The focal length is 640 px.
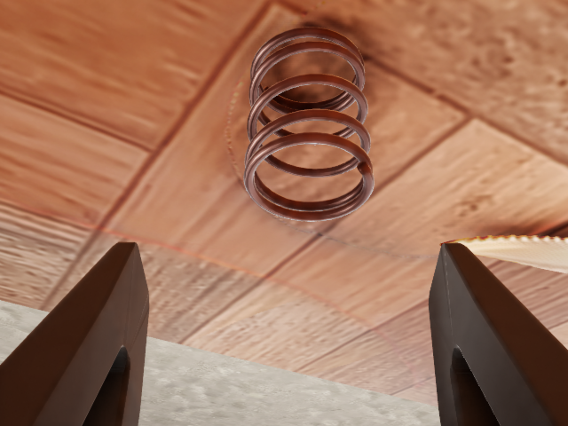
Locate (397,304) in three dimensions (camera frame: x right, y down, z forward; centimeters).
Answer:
(3.7, 3.0, 20.6)

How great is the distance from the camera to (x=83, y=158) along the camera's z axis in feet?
0.482

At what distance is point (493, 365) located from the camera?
0.237 feet

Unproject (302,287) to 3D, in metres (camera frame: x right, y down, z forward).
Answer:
(0.006, 0.023, 0.197)

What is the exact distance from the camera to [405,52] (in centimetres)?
12.0

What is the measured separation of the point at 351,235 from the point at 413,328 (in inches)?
2.55

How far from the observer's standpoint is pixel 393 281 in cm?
19.3

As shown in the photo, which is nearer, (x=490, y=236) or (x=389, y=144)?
(x=389, y=144)

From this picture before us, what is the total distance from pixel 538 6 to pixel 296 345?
0.507 ft

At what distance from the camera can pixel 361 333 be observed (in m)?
0.224

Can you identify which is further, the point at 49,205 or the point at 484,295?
the point at 49,205

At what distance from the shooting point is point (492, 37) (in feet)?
0.383

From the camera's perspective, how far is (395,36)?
11.7 centimetres

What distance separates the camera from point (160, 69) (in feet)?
0.408

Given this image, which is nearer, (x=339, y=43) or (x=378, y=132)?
(x=339, y=43)

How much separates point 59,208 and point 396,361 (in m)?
0.143

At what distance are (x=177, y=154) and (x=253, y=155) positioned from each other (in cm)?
4.8
